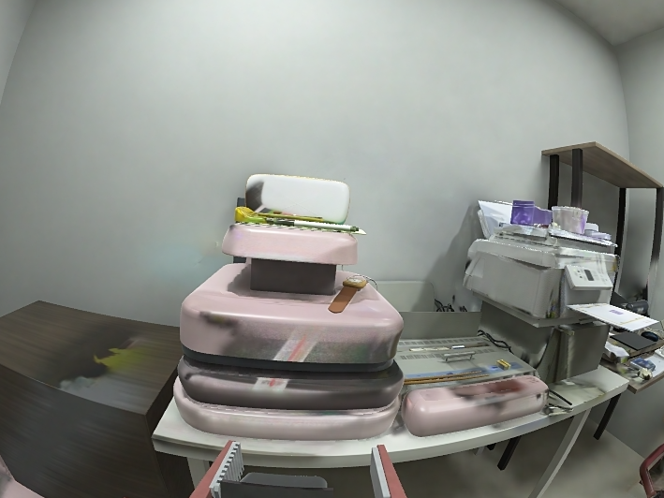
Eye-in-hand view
<question>The white printer near (538, 295) is how far from the camera? (Unit: inches) Digits only.</question>
<answer>23.7</answer>
<question>Which is the far one, the large pink machine near (310, 382) or the printed sheet near (595, 311)?</question>
<answer>printed sheet</answer>
<question>Let me know the depth of the point at (128, 83). (Unit: inches) Digits only.</question>
<answer>30.9</answer>
